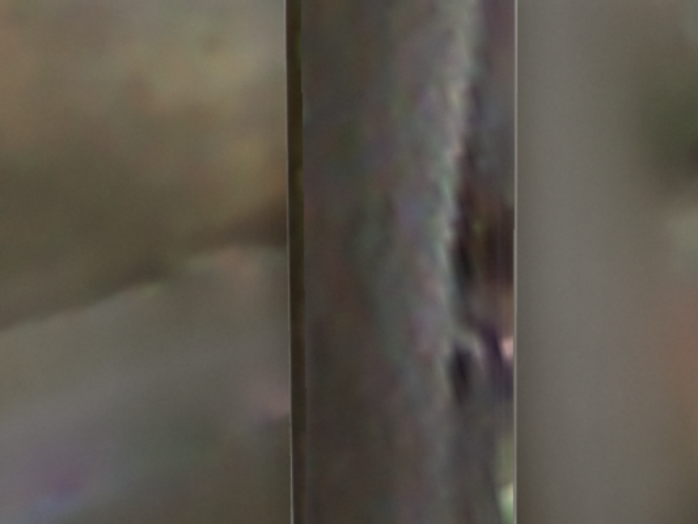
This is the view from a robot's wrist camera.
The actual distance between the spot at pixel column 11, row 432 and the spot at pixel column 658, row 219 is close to 0.12 m.
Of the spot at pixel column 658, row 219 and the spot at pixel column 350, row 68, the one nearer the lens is the spot at pixel column 350, row 68.
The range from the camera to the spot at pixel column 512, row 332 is 0.12 m.
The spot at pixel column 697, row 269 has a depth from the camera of 0.15 m.
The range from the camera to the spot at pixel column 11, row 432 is 0.15 m.
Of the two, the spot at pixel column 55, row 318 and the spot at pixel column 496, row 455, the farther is the spot at pixel column 55, row 318.
